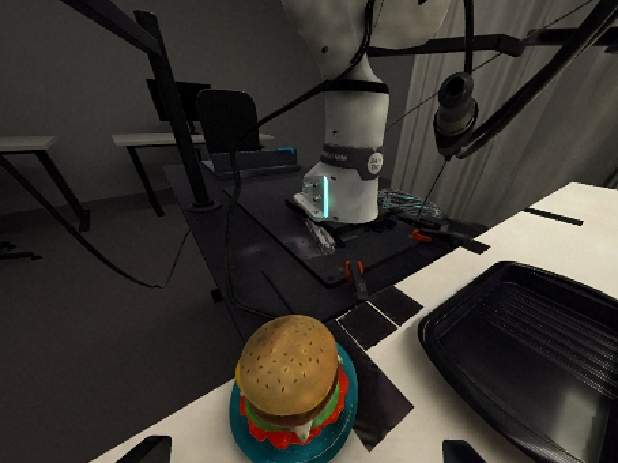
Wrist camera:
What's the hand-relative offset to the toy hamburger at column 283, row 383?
left by 18 millimetres, then up by 4 millimetres, then forward by 41 millimetres
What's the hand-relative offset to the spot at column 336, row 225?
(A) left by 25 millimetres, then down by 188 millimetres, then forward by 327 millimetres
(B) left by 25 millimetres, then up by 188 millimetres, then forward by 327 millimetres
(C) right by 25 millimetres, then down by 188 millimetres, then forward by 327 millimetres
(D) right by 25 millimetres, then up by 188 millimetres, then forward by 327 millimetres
D
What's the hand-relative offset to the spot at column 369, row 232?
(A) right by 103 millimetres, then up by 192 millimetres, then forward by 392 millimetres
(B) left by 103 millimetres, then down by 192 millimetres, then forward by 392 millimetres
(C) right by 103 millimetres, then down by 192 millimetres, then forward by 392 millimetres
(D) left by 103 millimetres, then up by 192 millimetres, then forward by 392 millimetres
A
